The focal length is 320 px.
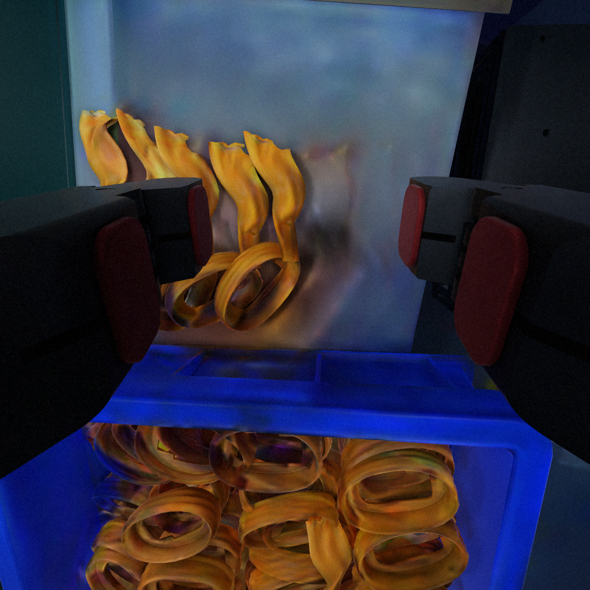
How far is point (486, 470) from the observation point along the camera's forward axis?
0.26 metres

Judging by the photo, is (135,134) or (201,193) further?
(135,134)

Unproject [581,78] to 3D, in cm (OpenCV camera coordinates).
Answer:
(48.3, -36.6, 54.3)

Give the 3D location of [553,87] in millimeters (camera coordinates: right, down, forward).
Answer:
(443, -356, 550)

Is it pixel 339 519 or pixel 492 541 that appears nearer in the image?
pixel 492 541

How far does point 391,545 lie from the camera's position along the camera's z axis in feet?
1.00

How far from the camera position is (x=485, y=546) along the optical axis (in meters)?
0.25

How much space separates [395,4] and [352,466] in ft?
1.21

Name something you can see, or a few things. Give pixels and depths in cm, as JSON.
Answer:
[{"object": "curled orange strip", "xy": [271, 159], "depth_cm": 27.9}]

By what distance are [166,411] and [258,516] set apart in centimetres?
12.9

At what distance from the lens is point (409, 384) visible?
0.928ft

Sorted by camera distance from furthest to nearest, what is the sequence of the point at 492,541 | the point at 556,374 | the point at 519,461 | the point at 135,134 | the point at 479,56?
the point at 479,56
the point at 135,134
the point at 492,541
the point at 519,461
the point at 556,374

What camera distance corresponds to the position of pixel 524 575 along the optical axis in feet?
0.77

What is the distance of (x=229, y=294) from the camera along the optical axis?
27.1 centimetres

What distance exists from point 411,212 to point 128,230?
112 mm

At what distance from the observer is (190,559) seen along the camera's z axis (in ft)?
1.00

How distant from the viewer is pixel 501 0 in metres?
0.25

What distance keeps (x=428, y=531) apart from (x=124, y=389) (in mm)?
259
